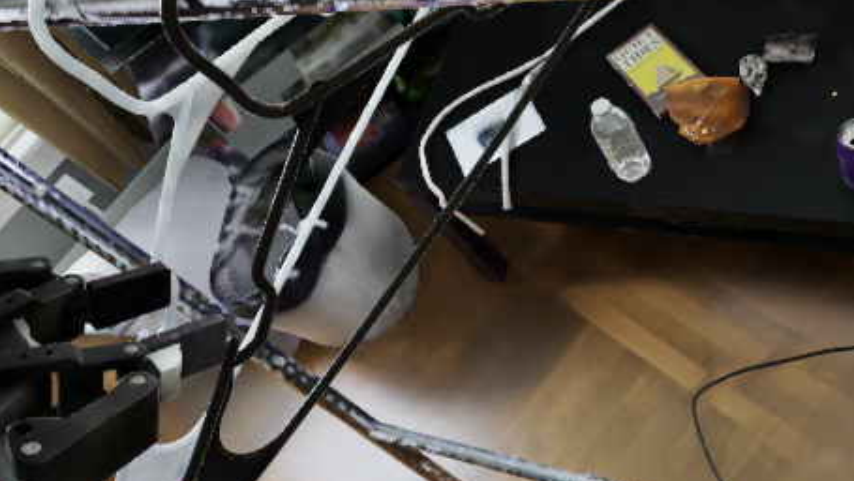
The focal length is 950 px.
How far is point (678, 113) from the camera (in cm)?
158.5
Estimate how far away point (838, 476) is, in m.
1.633
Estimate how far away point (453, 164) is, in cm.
184.5
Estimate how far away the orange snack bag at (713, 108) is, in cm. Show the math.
Actual span ≈ 11.2 cm
Opposite edges: (671, 117), (741, 103)
Span in the image = √((741 − 671)² + (117 − 103)²) = 71 px
Depth = focal length × actual span ÷ span in the image = 950 × 11.2 ÷ 71 = 149.9 cm
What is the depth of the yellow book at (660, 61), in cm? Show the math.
Actual span ≈ 10.8 cm
Opposite edges: (634, 88), (675, 47)
Span in the image = √((675 − 634)² + (88 − 47)²) = 58 px
Depth = focal length × actual span ÷ span in the image = 950 × 10.8 ÷ 58 = 176.9 cm
